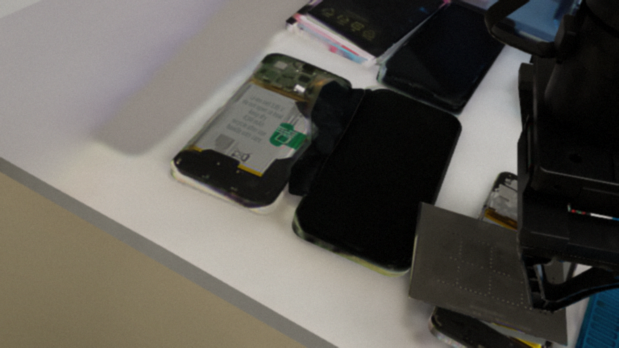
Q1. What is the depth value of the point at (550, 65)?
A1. 0.334 m.

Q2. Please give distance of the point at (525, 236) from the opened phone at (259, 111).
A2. 0.249 m.

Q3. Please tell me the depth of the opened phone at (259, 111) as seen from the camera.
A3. 0.484 m.

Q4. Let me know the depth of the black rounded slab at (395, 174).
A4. 0.453 m.

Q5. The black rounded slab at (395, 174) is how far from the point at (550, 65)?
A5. 0.146 m.

